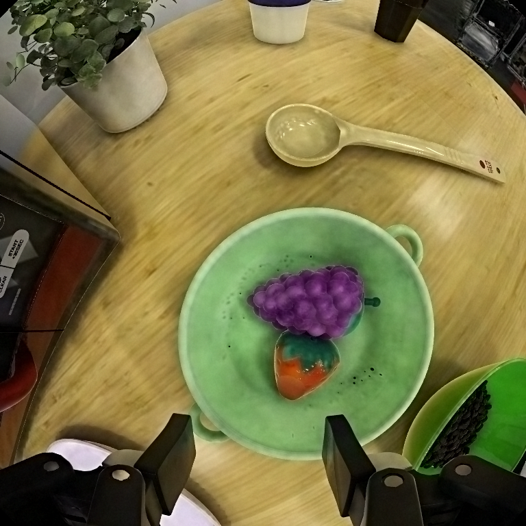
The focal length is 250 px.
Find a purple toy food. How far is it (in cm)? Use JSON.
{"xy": [277, 301], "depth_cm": 14.9}
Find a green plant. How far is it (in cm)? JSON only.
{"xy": [133, 79], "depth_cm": 16.3}
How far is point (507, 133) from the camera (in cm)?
20.4
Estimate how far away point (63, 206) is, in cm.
10.6
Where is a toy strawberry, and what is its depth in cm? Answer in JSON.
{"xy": [306, 364], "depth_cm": 13.5}
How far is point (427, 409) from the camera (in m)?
0.134
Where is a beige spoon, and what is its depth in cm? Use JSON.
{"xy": [299, 130], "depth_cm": 20.1}
